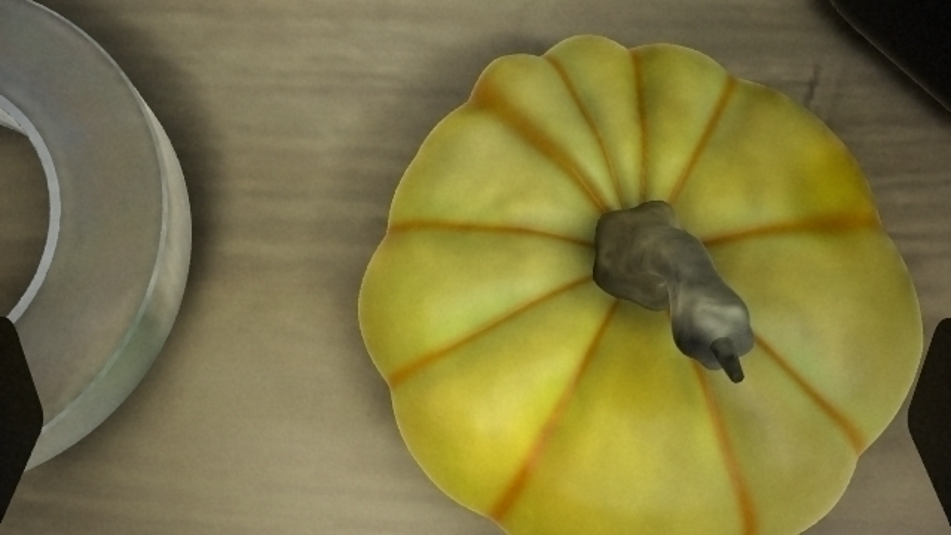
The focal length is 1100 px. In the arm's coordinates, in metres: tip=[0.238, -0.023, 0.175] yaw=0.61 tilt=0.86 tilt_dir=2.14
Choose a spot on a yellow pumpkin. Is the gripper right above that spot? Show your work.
Yellow pumpkin: pixel (559, 318)
Where the gripper would land: (450, 453)
Error right in the picture ≈ 0.023 m
Error up in the picture ≈ 0.028 m
Picture right, in the arm's axes = (cos(yaw), sin(yaw)) = (cos(0.61), sin(0.61)) = (0.820, 0.573)
Picture up, in the arm's axes = (-sin(yaw), cos(yaw)) = (-0.573, 0.820)
Move = error right · picture right + error up · picture up = 0.023 · (0.820, 0.573) + 0.028 · (-0.573, 0.820) = (0.003, 0.036) m
Goal = tip + move = (0.238, -0.023) + (0.003, 0.036) = (0.241, 0.013) m
Distance to move = √(0.003² + 0.036²) = 0.036 m
Lined up (within 0.02 m)? 0.036 ≥ 0.02, so no
